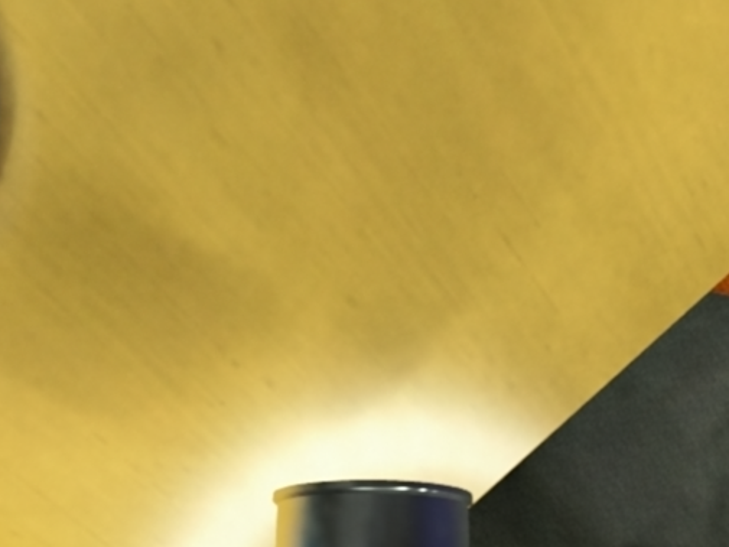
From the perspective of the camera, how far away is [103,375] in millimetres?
226

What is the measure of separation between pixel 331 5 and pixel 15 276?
191 mm

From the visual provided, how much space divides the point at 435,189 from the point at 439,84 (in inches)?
1.93

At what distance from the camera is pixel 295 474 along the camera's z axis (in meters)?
0.237

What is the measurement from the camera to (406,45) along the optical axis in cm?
25.5

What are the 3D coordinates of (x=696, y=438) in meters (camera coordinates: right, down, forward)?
(0.874, 0.445, 1.117)

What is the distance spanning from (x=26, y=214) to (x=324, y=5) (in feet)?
0.540

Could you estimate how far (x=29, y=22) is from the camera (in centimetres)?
23.1

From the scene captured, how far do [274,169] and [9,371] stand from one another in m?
0.158

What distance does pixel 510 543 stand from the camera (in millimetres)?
1030

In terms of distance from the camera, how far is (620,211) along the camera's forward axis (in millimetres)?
271

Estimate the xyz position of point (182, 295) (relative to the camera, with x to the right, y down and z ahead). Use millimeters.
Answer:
(-88, 16, 234)

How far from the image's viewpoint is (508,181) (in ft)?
0.857

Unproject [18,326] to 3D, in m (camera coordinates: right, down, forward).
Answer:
(-0.160, 0.030, 0.222)

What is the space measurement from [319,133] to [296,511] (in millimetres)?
186

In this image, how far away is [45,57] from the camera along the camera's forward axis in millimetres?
231

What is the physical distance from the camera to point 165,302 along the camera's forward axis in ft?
0.762

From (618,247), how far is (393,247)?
0.430 ft
